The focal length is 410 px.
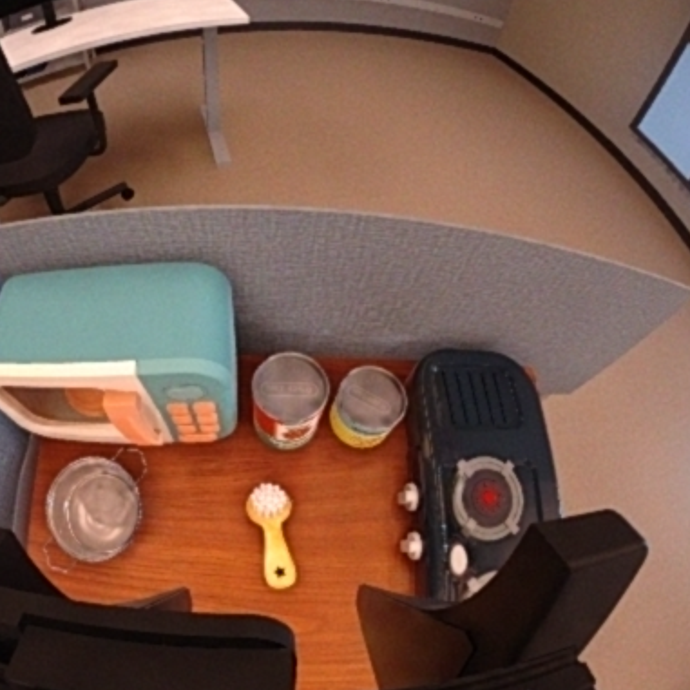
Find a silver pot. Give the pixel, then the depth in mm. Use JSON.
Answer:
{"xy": [75, 517], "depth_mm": 313}

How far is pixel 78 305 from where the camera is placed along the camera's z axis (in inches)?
10.59

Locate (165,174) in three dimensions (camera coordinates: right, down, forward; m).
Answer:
(-0.785, -0.802, 1.649)

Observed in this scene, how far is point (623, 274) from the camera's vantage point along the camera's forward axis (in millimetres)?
358

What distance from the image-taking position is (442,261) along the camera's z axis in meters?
0.346

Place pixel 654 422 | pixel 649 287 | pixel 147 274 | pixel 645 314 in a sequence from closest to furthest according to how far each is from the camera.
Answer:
pixel 147 274, pixel 649 287, pixel 645 314, pixel 654 422

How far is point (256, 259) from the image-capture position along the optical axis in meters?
0.328

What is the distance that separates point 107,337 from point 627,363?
1.978 m

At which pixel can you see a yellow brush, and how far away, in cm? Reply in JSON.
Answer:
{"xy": [268, 502], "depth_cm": 33.8}

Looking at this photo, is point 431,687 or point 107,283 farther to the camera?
point 107,283

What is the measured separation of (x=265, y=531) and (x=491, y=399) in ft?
0.883

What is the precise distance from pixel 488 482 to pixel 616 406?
57.76 inches

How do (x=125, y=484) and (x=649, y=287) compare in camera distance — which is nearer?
(x=125, y=484)

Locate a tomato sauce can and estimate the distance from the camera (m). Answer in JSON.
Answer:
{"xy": [265, 426], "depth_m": 0.356}

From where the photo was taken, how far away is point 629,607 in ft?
3.356

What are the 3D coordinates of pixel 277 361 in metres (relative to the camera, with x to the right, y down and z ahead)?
(-0.059, 0.014, 0.362)

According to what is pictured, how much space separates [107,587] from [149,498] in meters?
0.099

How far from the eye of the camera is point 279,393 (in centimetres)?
34.6

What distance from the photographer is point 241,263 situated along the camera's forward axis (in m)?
0.329

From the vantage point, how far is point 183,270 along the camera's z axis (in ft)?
0.986
